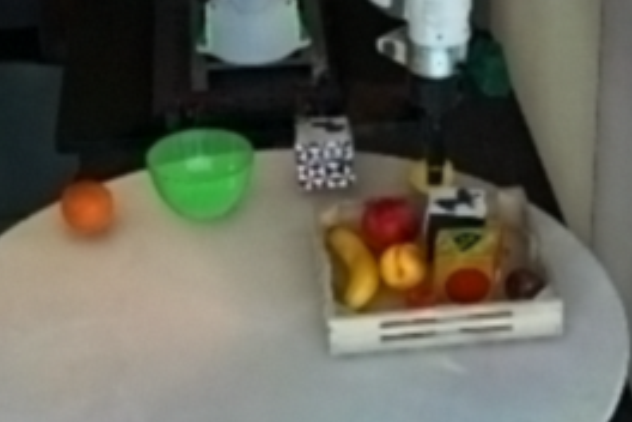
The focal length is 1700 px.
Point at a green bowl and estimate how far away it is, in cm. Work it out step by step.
Position in the image: (199, 176)
Endpoints: (149, 173), (250, 173)
Size in the image = 250 - 149 = 101 px
Physical size ~ 14.1 cm
Depth = focal length * physical size / size in the image = 1700 * 14.1 / 101 = 237.3 cm
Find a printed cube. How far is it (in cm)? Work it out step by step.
Position in the image: (319, 140)
Endpoints: (322, 117), (326, 186)
Size in the image = sqrt((326 - 322)**2 + (186 - 117)**2) = 69 px
Physical size ~ 10.4 cm
Depth = focal length * physical size / size in the image = 1700 * 10.4 / 69 = 256.2 cm
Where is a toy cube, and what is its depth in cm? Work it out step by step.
Position in the image: (458, 274)
Endpoints: (436, 264), (499, 264)
Size in the image = 499 - 436 = 63 px
Physical size ~ 8.2 cm
Depth = focal length * physical size / size in the image = 1700 * 8.2 / 63 = 221.3 cm
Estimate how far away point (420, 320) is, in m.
2.218
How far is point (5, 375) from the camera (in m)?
2.116
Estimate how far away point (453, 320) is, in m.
2.170
